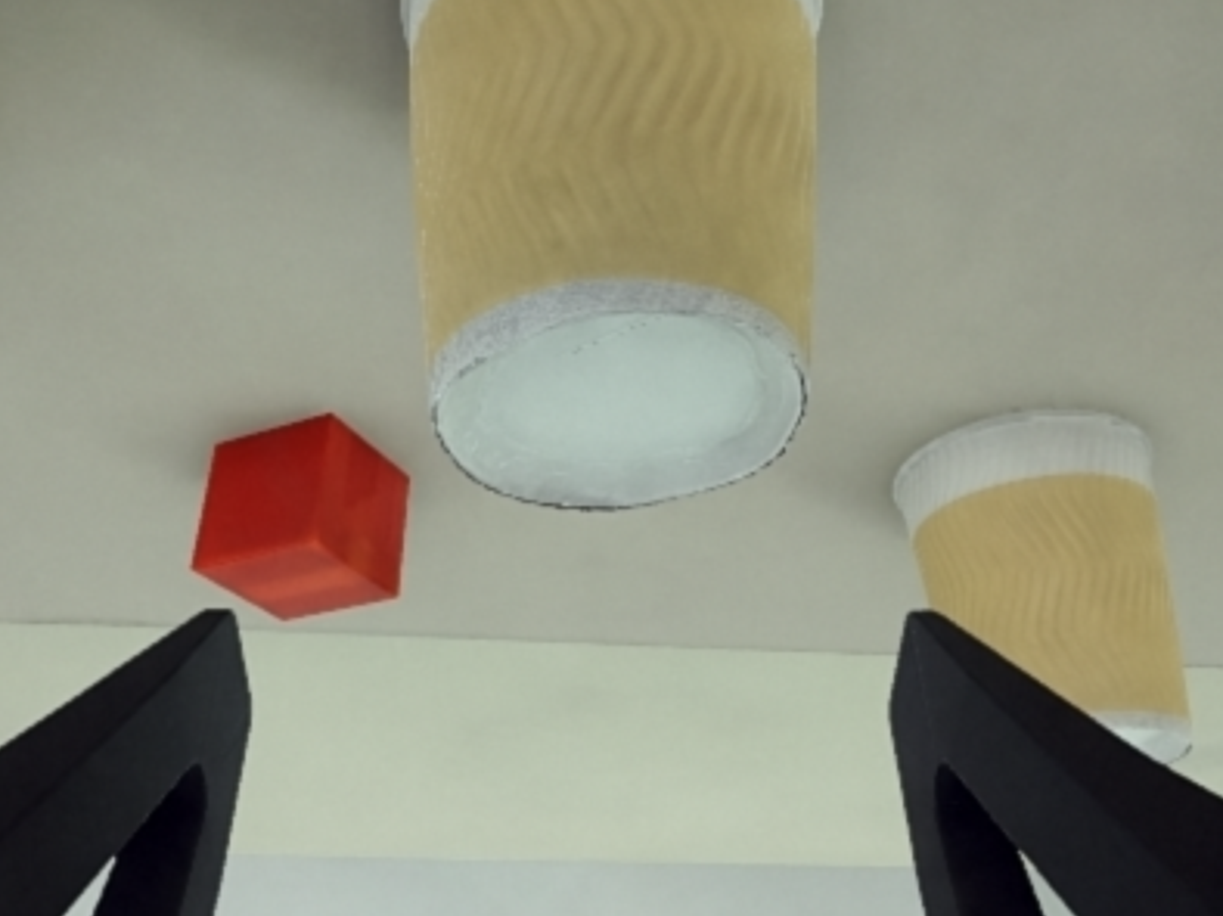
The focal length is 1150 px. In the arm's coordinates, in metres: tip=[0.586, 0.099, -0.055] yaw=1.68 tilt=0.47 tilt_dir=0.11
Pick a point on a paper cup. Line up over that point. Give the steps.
Paper cup: at (538, 63)
Where the gripper would land: (574, 313)
Offset right in the picture: about -0.005 m
Offset up in the picture: about 0.007 m
Picture right, in the arm's axes = (cos(yaw), sin(yaw)) = (cos(1.68), sin(1.68)) = (-0.109, 0.994)
Picture up, in the arm's axes = (-sin(yaw), cos(yaw)) = (-0.994, -0.109)
Move = offset right * picture right + offset up * picture up = -0.005 * (-0.109, 0.994) + 0.007 * (-0.994, -0.109) = (-0.006, -0.006) m
Target = tip + move = (0.586, 0.099) + (-0.006, -0.006) = (0.580, 0.093) m
Length of the move = sqrt((-0.006)^2 + (-0.006)^2) = 0.008 m
Lined up already (within 0.02 m)? 0.008 < 0.02, so yes
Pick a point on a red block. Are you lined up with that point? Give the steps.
Red block: at (280, 485)
Where the gripper would land: (574, 313)
Offset right in the picture: about -0.075 m
Offset up in the picture: about -0.155 m
Picture right, in the arm's axes = (cos(yaw), sin(yaw)) = (cos(1.68), sin(1.68)) = (-0.109, 0.994)
Picture up, in the arm's axes = (-sin(yaw), cos(yaw)) = (-0.994, -0.109)
Move = offset right * picture right + offset up * picture up = -0.075 * (-0.109, 0.994) + (-0.155) * (-0.994, -0.109) = (0.162, -0.058) m
Target = tip + move = (0.586, 0.099) + (0.162, -0.058) = (0.748, 0.041) m
Length of the move = sqrt(0.162^2 + (-0.058)^2) = 0.172 m
Lined up (within 0.02 m)? 0.172 >= 0.02, so no
